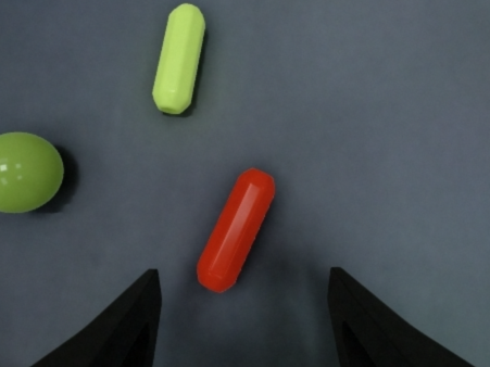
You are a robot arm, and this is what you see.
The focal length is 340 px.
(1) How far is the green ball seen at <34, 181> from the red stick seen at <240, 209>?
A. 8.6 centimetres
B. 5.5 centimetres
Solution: A
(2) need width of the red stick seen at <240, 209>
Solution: 1.7 centimetres
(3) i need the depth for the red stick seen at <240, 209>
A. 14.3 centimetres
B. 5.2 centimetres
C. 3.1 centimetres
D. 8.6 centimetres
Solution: A
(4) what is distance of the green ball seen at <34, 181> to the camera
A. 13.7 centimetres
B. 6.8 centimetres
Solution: A
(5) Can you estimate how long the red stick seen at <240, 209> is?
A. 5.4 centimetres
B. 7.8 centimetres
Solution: A
